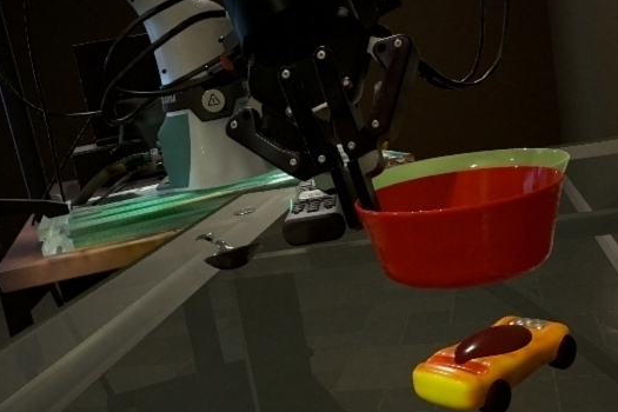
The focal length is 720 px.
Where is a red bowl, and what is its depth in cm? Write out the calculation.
Pixel: (449, 231)
Endpoints: (371, 242), (556, 216)
Size in pixels = sqrt((556 - 371)**2 + (242 - 216)**2) = 187 px
Actual size ~ 10.0 cm
Depth = focal length * actual size / size in pixels = 720 * 10.0 / 187 = 38.5 cm
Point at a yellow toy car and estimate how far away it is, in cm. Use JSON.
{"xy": [505, 344], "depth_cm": 25.8}
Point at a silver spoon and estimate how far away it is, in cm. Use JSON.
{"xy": [216, 260], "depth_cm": 50.2}
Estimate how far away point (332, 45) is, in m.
0.434
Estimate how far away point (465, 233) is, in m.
0.366
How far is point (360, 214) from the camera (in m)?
0.407
